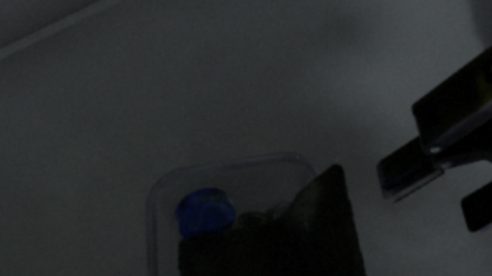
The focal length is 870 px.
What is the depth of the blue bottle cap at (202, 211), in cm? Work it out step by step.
True size: about 4.0 cm
Opposite edges: (174, 216), (233, 206)
Size in pixels = sqrt((233 - 174)^2 + (216 - 206)^2) = 60 px
Distance = focal length * true size / size in pixels = 870 * 4.0 / 60 = 58.0 cm
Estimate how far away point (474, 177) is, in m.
0.617
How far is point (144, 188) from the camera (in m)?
0.629
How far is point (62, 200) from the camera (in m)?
0.627
